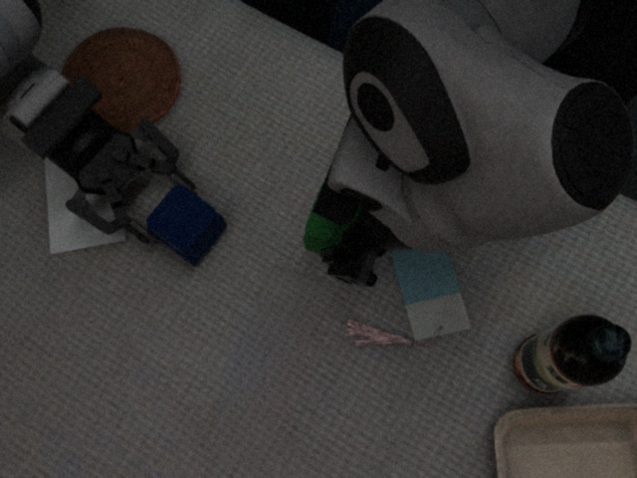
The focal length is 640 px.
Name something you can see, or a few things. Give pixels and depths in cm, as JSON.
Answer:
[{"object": "blue block", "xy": [191, 224], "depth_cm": 70.8}, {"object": "bottle", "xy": [554, 367], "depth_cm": 60.0}]

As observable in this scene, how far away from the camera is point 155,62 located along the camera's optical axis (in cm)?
83.9

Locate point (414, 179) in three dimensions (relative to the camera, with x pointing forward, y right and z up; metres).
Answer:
(0.408, 0.061, 0.038)

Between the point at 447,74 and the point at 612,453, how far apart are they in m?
0.529

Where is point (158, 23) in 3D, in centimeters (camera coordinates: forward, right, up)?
(86.5, -21.7, 29.2)

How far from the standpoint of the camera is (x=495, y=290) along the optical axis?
74.8 centimetres

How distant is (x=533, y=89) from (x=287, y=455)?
0.499m

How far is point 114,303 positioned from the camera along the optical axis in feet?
2.467

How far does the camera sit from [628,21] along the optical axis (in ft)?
2.336

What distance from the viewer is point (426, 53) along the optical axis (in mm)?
351

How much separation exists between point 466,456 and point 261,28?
596 millimetres

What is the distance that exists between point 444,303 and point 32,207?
0.516 metres

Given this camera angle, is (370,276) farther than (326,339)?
No

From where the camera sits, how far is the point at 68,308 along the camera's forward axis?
2.465 ft

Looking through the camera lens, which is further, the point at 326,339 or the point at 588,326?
the point at 326,339

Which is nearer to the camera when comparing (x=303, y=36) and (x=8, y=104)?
(x=8, y=104)

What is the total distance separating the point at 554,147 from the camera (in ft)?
1.096

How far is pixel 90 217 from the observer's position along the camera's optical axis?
71.4 cm
